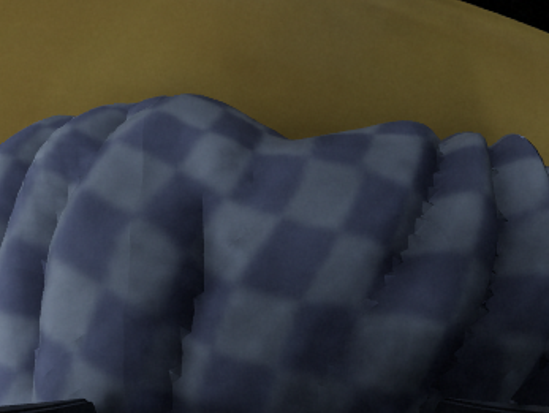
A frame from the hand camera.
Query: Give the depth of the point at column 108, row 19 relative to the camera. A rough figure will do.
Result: 20 centimeters
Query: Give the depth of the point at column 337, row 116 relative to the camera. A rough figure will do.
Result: 18 centimeters
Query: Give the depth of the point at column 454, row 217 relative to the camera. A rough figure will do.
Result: 12 centimeters
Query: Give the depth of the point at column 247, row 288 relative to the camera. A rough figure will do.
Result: 11 centimeters
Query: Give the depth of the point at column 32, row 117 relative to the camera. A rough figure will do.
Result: 18 centimeters
